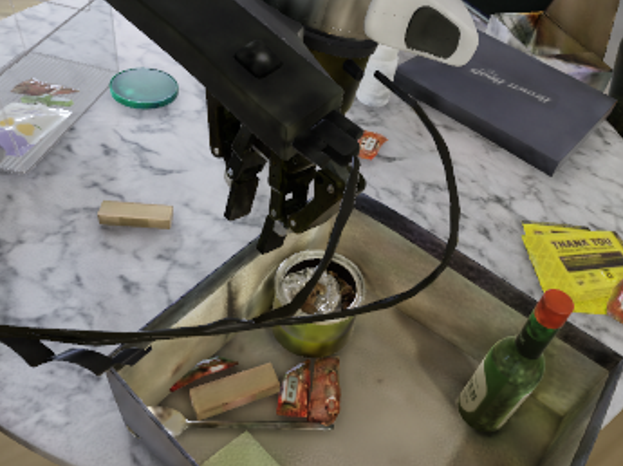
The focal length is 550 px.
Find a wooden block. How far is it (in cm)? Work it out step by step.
Pixel: (251, 382)
Opposite edges: (193, 405), (275, 377)
Apparent size = √((275 − 193)² + (405 − 377)²) = 87 px
Physical size ≈ 7.3 cm
Depth = focal length × physical size / apparent size = 550 × 7.3 / 87 = 46.1 cm
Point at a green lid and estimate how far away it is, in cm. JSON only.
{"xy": [152, 85], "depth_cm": 78.0}
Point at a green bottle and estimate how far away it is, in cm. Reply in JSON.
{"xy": [479, 407], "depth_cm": 49.3}
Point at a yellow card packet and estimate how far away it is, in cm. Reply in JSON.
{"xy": [566, 262], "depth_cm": 69.8}
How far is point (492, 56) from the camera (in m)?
1.000
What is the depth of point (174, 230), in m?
0.619
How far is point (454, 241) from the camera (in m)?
0.274
